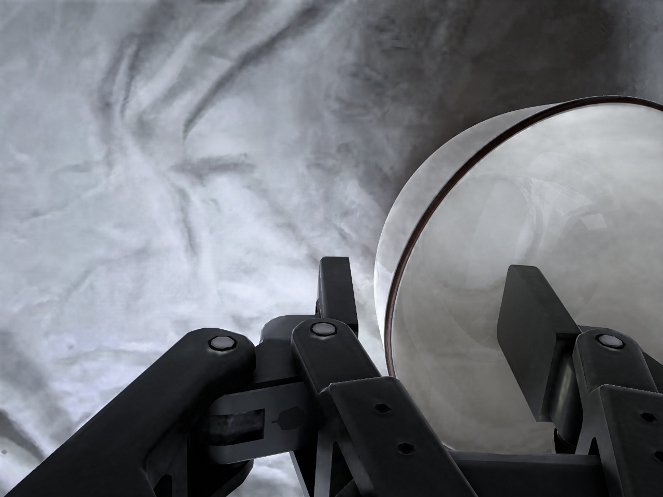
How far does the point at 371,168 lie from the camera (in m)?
0.218

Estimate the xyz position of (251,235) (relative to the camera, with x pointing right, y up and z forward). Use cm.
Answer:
(-2.5, 0.4, 21.4)

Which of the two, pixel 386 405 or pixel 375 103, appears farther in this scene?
pixel 375 103

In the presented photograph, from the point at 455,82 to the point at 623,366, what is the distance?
0.122 meters

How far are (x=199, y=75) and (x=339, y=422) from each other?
4.98 inches

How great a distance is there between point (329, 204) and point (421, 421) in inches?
5.20

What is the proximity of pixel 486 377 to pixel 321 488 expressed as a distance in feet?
0.427

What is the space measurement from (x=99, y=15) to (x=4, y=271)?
7.7 cm

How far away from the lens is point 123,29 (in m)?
0.180

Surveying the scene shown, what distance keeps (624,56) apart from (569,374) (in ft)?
0.478

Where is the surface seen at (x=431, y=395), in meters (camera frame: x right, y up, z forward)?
(0.030, -0.044, 0.202)

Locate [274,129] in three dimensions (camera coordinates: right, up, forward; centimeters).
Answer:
(-1.7, 3.6, 20.3)

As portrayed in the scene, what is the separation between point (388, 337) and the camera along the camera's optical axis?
169 millimetres

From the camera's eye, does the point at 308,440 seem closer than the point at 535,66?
Yes

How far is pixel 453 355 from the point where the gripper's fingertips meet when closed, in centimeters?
6.2

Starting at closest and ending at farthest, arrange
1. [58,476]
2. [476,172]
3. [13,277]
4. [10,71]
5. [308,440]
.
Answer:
[58,476], [308,440], [10,71], [13,277], [476,172]

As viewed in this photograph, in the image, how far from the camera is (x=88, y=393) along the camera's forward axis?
0.216 m

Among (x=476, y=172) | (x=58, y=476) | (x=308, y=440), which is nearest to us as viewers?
(x=58, y=476)

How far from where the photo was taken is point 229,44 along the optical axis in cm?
19.0

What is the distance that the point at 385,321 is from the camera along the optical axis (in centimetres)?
16.8

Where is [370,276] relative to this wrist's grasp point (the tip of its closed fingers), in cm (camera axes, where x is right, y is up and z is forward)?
(-1.0, 0.1, 6.1)

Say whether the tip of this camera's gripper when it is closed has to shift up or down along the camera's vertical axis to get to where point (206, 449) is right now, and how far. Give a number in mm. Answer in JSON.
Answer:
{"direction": "down", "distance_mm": 24}

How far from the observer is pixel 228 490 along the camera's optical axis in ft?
0.391

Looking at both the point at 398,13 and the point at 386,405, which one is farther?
the point at 398,13

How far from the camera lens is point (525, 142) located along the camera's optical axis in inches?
8.20

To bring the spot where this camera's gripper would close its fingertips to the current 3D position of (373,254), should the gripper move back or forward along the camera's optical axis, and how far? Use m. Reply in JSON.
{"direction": "forward", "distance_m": 0.059}

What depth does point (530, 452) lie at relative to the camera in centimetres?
20.5
